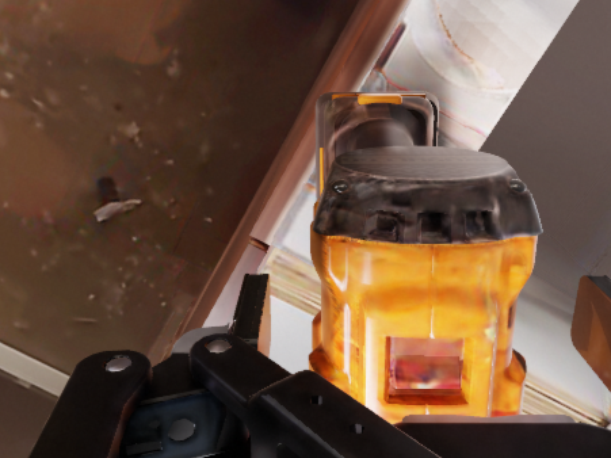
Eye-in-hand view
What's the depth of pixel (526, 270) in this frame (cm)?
approx. 13.9 cm
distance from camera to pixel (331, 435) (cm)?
approx. 8.2 cm
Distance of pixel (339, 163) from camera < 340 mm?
yes
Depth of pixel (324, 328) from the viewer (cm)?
approx. 15.8 cm
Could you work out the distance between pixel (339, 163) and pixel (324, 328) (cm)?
approx. 4.6 cm
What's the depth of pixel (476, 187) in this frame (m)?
approx. 0.133 m
